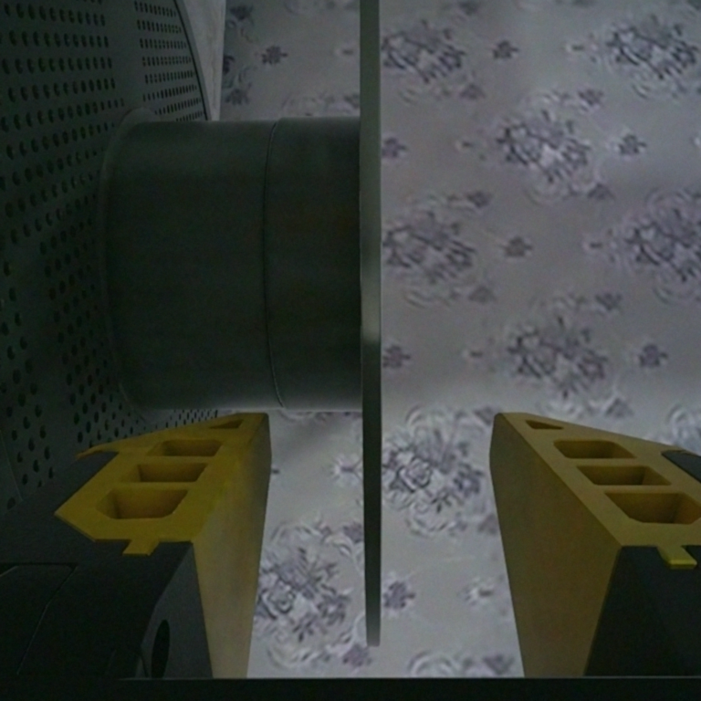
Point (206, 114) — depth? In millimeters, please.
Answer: ~267 mm
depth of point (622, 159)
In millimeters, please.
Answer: ~378 mm
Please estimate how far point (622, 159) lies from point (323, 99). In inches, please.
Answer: ~6.5 in
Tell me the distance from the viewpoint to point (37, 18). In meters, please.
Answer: ~0.134 m
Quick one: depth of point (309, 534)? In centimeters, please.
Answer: ~33.9 cm
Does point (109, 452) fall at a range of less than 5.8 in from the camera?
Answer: yes
